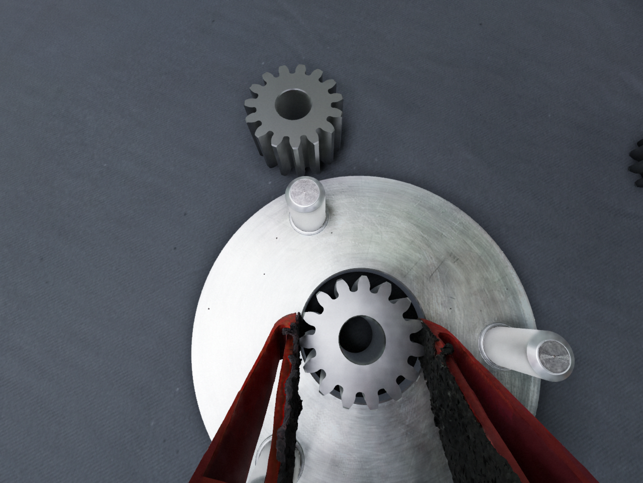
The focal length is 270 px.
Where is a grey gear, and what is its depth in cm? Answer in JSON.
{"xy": [335, 360], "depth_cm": 8.8}
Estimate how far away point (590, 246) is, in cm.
12.3
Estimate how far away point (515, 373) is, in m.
0.104
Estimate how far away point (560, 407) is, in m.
0.108
